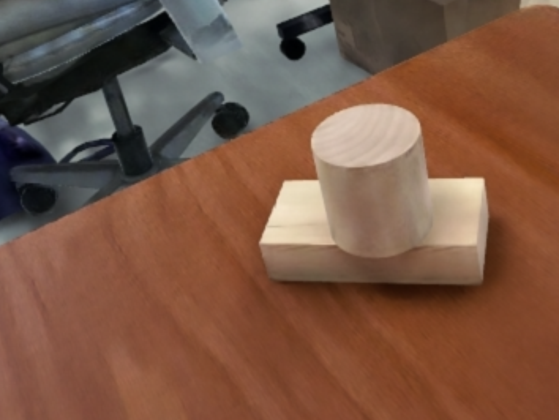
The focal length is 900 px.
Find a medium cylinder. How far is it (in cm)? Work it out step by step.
Pixel: (381, 188)
Opposite edges: (359, 105), (390, 257)
Size in pixels = √((390 − 359)² + (257 − 105)²) = 155 px
Actual size ≈ 4.1 cm
Distance from the camera = focal length × actual size ÷ size in pixels = 900 × 4.1 ÷ 155 = 23.8 cm
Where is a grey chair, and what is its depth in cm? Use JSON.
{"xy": [41, 45], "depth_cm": 106.2}
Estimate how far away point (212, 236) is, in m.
0.283
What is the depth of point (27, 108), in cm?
109.8
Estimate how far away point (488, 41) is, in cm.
34.9
